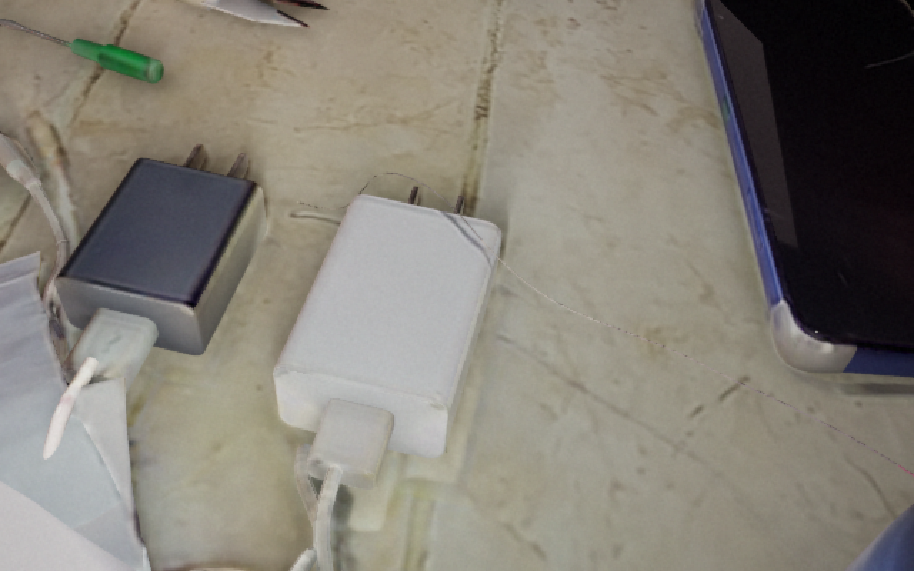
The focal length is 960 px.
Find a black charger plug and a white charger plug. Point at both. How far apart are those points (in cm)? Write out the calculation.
Black charger plug: pixel (136, 257), depth ~ 22.8 cm
White charger plug: pixel (362, 356), depth ~ 20.9 cm
Offset in the image plane ~ 6.0 cm
Depth offset = 22.8 - 20.9 = 1.9 cm
Total distance = sqrt(offset in the image plane**2 + depth offset**2) = sqrt(6.0**2 + 1.9**2) = 6.3 cm
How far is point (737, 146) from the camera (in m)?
0.289
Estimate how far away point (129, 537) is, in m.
0.195
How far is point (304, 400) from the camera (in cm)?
21.3
